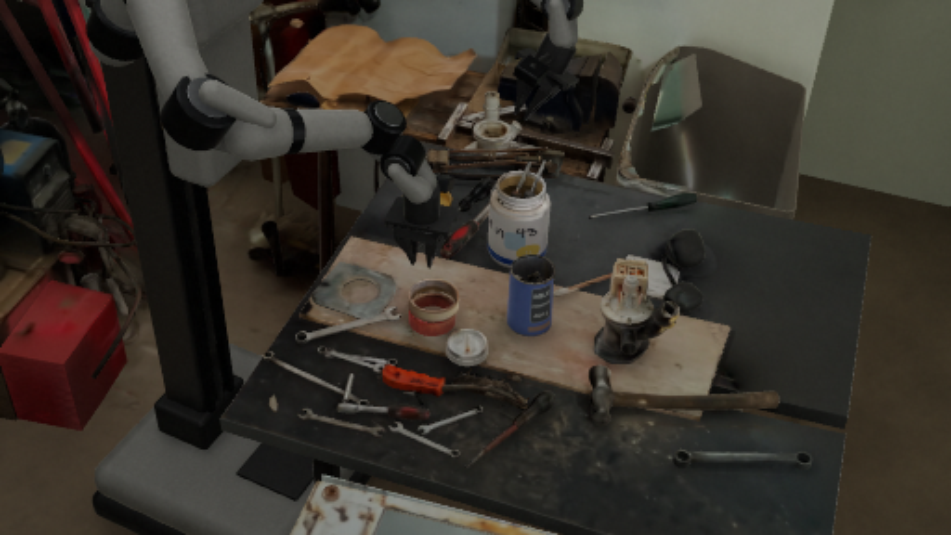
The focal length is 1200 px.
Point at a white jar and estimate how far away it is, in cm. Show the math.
Location: (515, 233)
Endpoints: (488, 219), (549, 219)
Apparent span = 549 − 488 = 61 px
Physical span ≈ 10.3 cm
Depth = focal length × physical span / apparent span = 1200 × 10.3 / 61 = 202.6 cm
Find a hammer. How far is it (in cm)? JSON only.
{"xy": [762, 400], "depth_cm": 183.6}
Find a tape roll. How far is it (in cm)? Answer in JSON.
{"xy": [444, 316], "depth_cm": 193.5}
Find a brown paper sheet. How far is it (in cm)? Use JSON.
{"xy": [396, 73], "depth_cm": 267.7}
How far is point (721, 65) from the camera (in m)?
2.667
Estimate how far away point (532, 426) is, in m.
1.823
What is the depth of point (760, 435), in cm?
182.4
